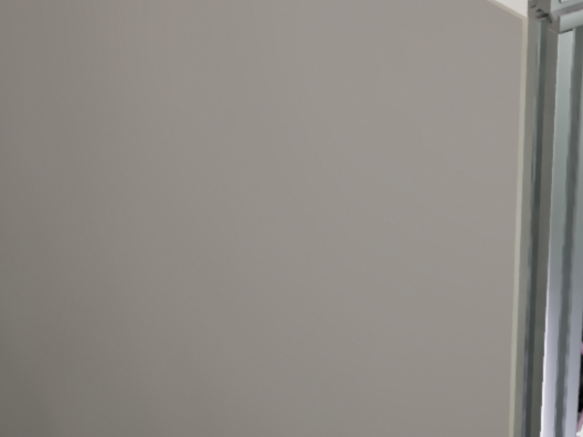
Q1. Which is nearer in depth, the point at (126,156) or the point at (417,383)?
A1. The point at (417,383).

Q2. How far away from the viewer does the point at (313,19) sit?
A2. It's about 4.2ft away.

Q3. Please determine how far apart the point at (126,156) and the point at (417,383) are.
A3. They're about 1.5ft apart.

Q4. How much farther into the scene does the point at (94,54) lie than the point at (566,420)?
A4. 1.5ft.

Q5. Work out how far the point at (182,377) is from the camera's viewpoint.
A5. It's about 5.6ft away.

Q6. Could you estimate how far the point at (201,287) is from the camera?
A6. Roughly 5.2ft.

